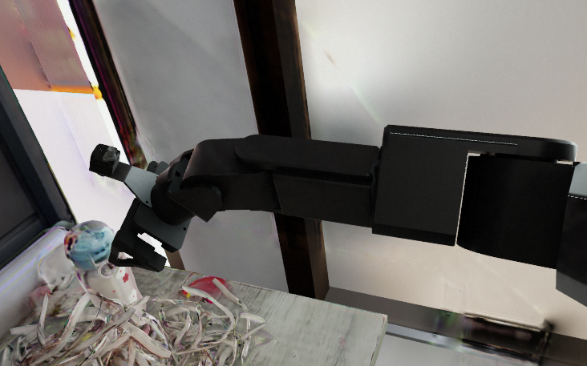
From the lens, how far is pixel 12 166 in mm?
816

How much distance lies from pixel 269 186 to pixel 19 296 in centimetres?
52.1

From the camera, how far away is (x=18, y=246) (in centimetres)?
85.2

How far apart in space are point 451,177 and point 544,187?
7.4cm

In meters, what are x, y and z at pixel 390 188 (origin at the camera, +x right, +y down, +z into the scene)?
(0.088, 0.005, 0.437)

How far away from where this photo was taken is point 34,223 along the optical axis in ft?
2.875

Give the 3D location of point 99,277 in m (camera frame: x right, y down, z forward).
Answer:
(-0.286, 0.140, 0.712)

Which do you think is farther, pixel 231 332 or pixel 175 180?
pixel 231 332

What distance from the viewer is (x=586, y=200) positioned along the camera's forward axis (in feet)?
0.829

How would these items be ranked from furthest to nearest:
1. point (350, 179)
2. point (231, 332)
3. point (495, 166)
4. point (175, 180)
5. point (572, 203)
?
1. point (231, 332)
2. point (175, 180)
3. point (350, 179)
4. point (495, 166)
5. point (572, 203)

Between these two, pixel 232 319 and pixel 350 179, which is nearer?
pixel 350 179

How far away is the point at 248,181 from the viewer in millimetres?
496

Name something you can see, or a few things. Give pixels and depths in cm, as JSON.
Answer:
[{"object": "long flat strip", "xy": [127, 315], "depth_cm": 58.4}]

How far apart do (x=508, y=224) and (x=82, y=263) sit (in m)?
0.577

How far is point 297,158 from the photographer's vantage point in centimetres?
47.5

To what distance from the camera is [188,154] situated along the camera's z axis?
55.9 centimetres

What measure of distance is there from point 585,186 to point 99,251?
622 mm

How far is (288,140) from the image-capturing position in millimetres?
497
